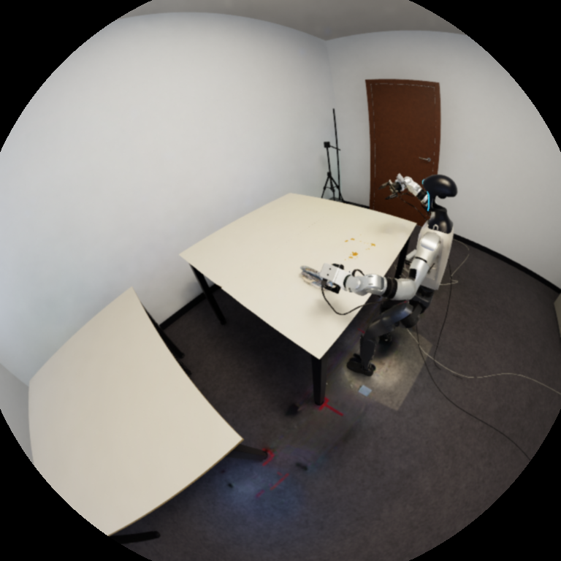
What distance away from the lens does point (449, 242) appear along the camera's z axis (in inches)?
23.90

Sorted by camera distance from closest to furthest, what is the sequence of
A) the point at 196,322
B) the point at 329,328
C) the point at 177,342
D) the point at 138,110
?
1. the point at 329,328
2. the point at 138,110
3. the point at 177,342
4. the point at 196,322

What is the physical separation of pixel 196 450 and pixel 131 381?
0.426 meters

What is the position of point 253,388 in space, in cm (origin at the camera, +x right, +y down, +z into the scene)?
(-19.3, 76.0, 136.0)

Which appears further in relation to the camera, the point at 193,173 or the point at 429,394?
the point at 193,173

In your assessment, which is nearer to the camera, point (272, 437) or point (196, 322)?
point (272, 437)

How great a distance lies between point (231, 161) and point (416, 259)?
179.0cm

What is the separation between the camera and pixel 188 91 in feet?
3.698

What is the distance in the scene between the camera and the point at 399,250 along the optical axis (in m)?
1.042

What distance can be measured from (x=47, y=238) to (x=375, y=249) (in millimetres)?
2185

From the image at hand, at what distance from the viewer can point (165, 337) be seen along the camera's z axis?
4.654ft

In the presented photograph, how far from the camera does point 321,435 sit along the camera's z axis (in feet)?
3.422

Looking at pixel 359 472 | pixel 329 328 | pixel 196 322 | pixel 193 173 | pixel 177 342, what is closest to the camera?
pixel 329 328

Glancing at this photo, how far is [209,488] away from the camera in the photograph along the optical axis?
2.664 ft

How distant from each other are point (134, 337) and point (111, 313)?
0.371 meters

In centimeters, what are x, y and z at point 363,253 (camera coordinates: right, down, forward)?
(44.1, -14.6, 106.7)

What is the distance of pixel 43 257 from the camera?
0.831 metres

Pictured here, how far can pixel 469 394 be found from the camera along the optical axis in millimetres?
939

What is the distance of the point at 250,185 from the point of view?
2.014m

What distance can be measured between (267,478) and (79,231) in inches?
80.99

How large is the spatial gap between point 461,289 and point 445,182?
5.836 feet

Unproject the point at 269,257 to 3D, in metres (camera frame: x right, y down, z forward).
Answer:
(-0.062, -0.126, 1.159)

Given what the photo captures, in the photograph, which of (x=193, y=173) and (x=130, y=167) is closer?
(x=130, y=167)
